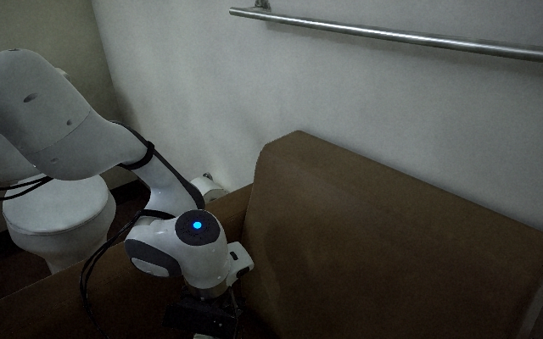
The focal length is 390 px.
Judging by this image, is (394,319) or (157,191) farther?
(157,191)

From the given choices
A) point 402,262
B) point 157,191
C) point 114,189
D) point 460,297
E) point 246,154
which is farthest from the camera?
point 114,189

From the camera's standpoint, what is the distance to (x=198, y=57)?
46.92 inches

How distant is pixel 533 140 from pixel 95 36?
186.4 centimetres

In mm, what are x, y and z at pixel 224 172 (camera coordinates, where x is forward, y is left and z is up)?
(1340, 161, -10)

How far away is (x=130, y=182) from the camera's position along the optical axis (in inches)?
87.94

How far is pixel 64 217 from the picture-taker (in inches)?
53.11

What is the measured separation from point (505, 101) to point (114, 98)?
1.867m

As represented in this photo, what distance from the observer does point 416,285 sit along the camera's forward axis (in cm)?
59.4

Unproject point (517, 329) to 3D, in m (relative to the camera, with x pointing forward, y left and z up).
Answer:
(0.512, -0.321, -0.209)

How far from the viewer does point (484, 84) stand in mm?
566

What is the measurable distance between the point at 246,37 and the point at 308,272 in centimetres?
58.3

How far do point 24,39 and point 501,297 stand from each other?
6.330ft

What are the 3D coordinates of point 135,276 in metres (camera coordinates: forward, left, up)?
(0.781, 0.271, -0.214)

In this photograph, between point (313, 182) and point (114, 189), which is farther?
point (114, 189)

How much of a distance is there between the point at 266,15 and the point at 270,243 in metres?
0.466

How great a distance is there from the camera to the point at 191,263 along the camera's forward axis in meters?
0.636

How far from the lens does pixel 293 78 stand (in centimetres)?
88.8

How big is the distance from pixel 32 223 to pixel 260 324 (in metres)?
0.894

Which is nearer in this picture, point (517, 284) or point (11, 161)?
point (517, 284)

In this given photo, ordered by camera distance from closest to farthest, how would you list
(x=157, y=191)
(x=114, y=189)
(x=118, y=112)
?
(x=157, y=191) → (x=118, y=112) → (x=114, y=189)

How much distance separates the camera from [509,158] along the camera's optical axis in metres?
0.576

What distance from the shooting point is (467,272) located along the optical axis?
543 millimetres
